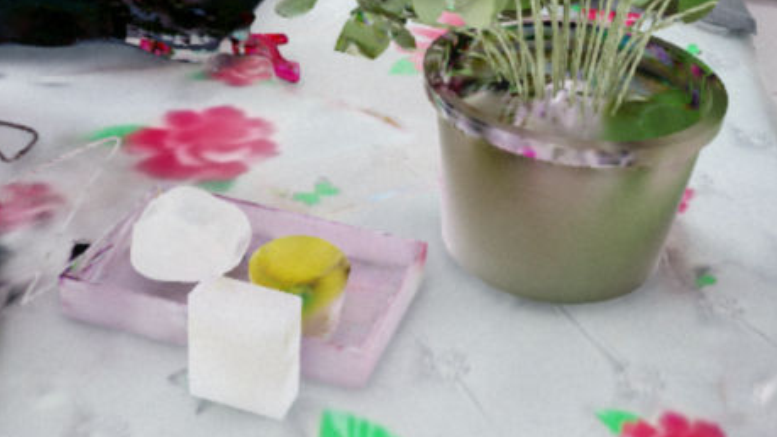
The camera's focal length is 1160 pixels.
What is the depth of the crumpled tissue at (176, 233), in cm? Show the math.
Real span ≈ 7.8 cm
Edge pixels: (132, 233), (251, 233)
Span in the image = 251 - 132 = 119 px
Distance = focal length * real span / span in the image = 1160 * 7.8 / 119 = 76.0 cm
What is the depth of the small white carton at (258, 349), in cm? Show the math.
Real span ≈ 6.6 cm
Edge pixels: (188, 332), (299, 360)
Span in the image = sqrt((299 - 188)^2 + (360 - 332)^2) = 114 px
Distance = focal length * real span / span in the image = 1160 * 6.6 / 114 = 67.2 cm
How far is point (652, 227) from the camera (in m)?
0.783
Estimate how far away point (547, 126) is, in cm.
77.8
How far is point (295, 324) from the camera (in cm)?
66.8
